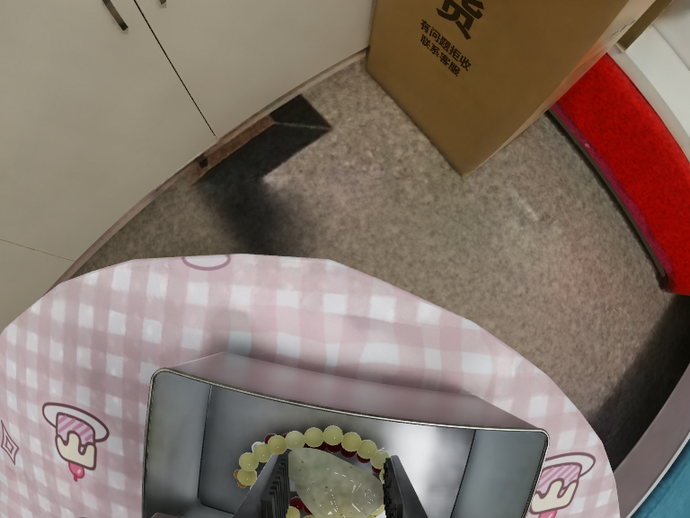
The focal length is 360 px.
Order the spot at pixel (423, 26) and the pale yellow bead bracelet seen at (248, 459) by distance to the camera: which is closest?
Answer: The pale yellow bead bracelet seen at (248, 459) is nearer.
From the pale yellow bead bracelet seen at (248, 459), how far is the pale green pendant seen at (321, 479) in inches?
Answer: Estimated: 1.6 inches.
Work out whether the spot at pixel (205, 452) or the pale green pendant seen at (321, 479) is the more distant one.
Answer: The spot at pixel (205, 452) is the more distant one.
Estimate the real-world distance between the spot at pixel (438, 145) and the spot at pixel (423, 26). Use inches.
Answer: Straight line: 13.8 inches.
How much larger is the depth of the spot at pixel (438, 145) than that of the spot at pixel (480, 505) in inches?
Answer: 31.6 inches farther.
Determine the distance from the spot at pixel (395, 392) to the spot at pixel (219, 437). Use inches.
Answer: I get 3.8 inches.
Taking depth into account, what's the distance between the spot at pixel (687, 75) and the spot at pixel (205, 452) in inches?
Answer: Approximately 53.8 inches.
